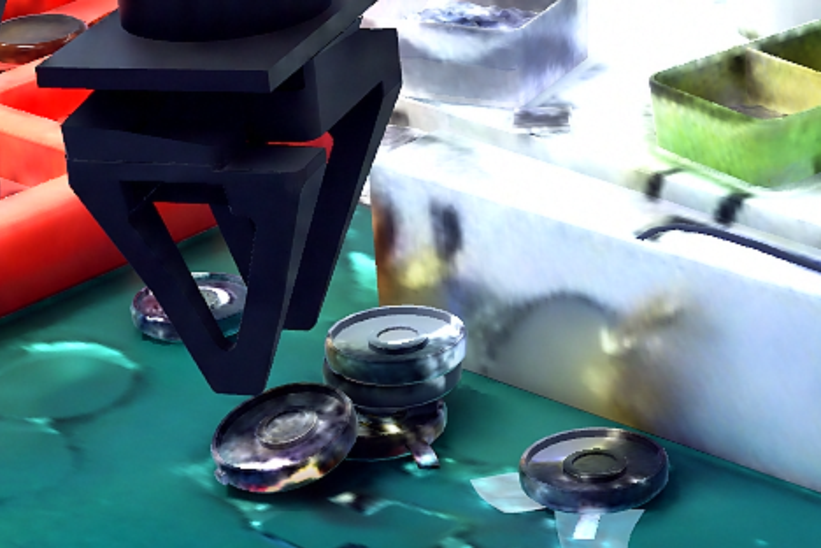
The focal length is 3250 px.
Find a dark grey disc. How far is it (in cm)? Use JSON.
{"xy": [618, 455], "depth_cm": 97.5}
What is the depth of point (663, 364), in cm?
99.1
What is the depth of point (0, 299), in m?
1.128
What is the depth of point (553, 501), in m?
0.960
